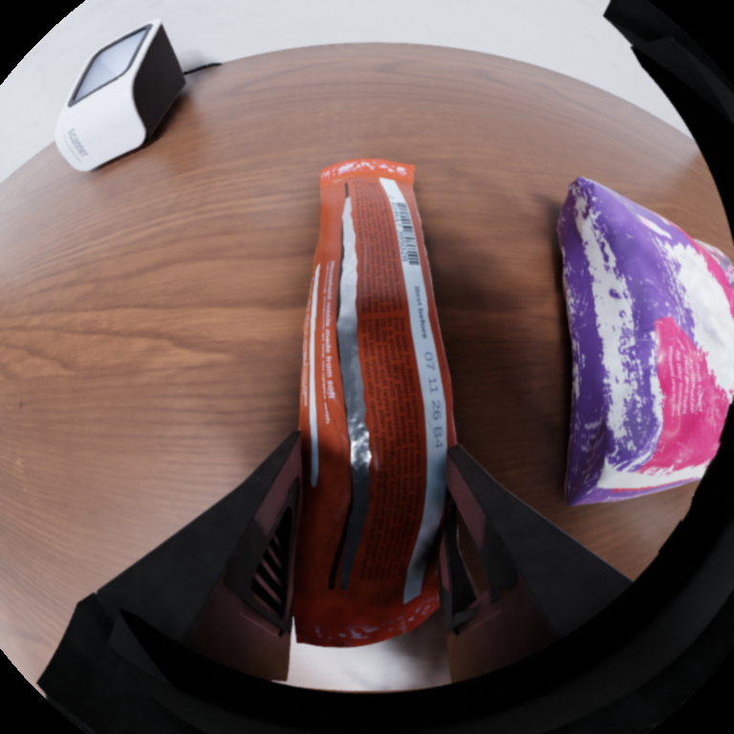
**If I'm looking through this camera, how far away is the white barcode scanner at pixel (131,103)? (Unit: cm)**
12.7 centimetres

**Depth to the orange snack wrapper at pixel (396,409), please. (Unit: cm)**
8.3 centimetres

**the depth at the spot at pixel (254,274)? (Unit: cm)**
13.4 centimetres

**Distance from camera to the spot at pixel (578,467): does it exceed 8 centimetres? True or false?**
true

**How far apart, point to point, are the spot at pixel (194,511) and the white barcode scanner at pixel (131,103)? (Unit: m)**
0.268 metres

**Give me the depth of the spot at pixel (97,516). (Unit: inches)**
4.0 inches

